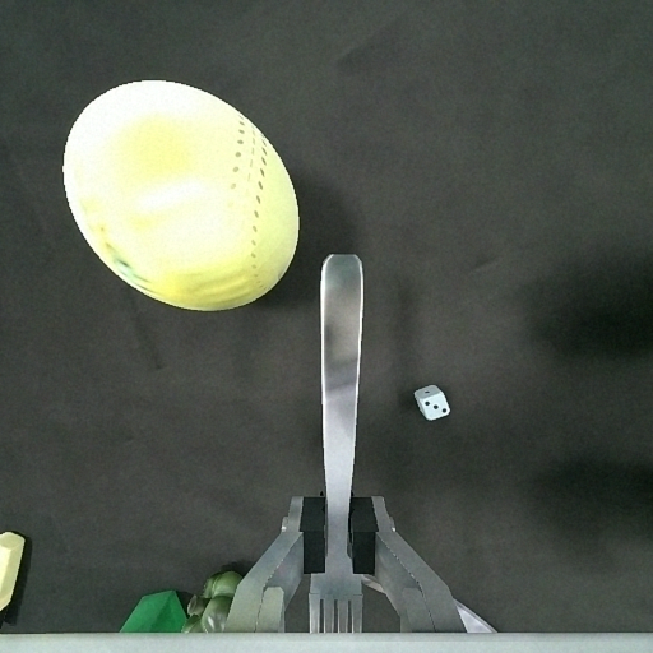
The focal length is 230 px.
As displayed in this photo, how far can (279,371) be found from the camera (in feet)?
0.559

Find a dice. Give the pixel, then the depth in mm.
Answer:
[438, 408], 148 mm

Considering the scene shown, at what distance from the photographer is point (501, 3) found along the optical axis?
136 millimetres

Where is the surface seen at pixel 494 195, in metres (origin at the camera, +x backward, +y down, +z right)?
(-0.147, -0.085, 0.109)

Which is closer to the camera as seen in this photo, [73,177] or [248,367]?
[73,177]

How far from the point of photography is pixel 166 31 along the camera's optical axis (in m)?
0.150

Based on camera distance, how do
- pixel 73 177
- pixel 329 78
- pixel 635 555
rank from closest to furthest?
pixel 73 177 < pixel 329 78 < pixel 635 555

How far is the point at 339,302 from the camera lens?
0.291 ft

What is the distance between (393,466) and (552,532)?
0.127 m

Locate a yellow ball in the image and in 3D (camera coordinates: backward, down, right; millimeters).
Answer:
(230,227), at (-82, -35, -35)

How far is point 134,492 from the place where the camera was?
0.191 metres

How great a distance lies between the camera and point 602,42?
0.441 feet

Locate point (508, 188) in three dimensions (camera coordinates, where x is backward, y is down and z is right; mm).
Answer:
(-146, -89, 117)

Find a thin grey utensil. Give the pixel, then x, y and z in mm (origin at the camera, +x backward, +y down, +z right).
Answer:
(337, 387), at (-90, 24, 4)

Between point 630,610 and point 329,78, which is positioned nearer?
point 329,78

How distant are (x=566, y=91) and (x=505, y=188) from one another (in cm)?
6.3

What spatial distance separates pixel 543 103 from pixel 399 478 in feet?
0.875

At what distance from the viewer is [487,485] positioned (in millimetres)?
169

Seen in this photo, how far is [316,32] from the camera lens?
144mm

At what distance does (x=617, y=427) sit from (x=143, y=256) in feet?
0.962
